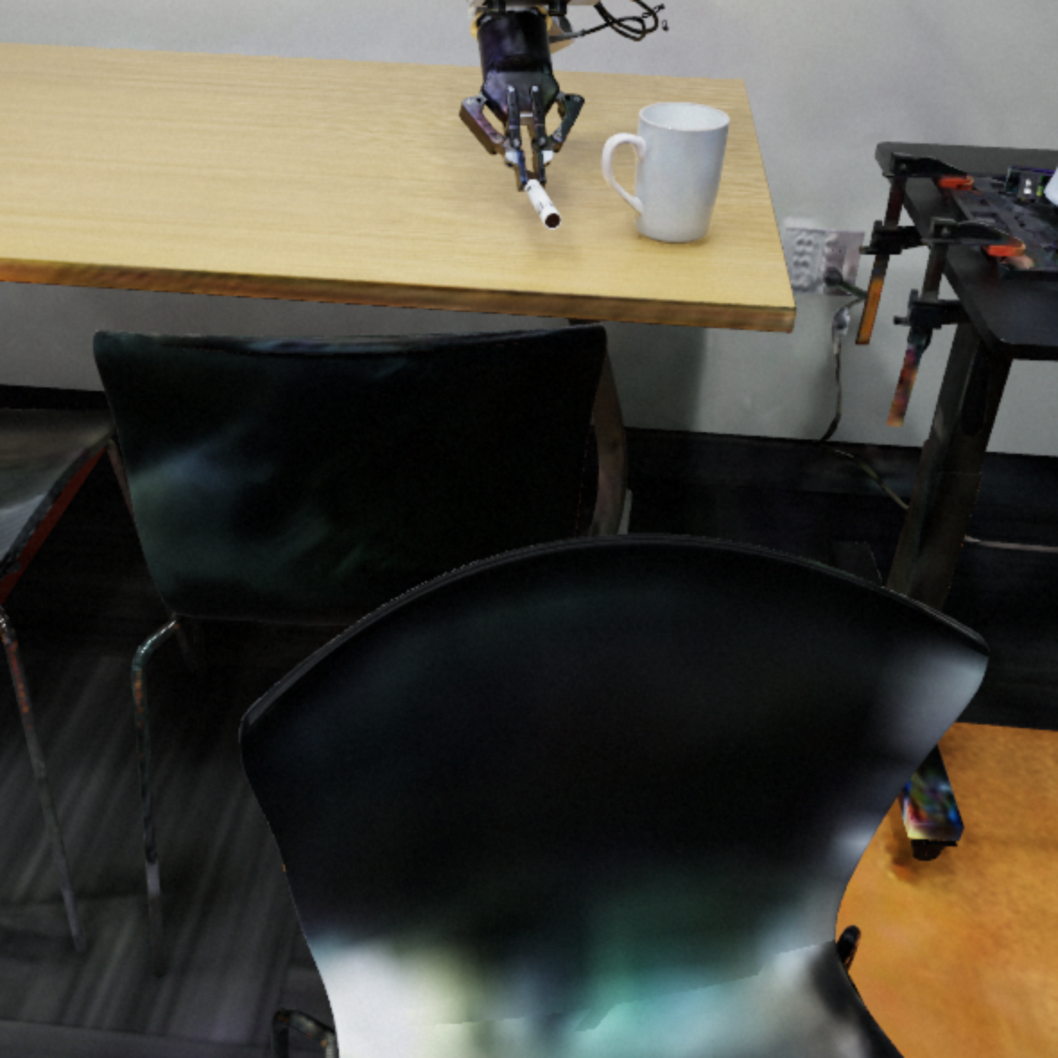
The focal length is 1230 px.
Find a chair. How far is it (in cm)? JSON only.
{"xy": [390, 481], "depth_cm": 112.6}
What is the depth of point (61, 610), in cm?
199.2
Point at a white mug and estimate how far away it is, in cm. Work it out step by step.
Pixel: (666, 131)
Opposite edges: (649, 240), (672, 102)
Span in pixels = √((672 - 649)² + (240 - 102)²) = 140 px
Actual span ≈ 14.3 cm
Depth = focal length · actual span / span in pixels = 1230 · 14.3 / 140 = 125.6 cm
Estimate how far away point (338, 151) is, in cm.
149.5
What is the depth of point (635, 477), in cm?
235.5
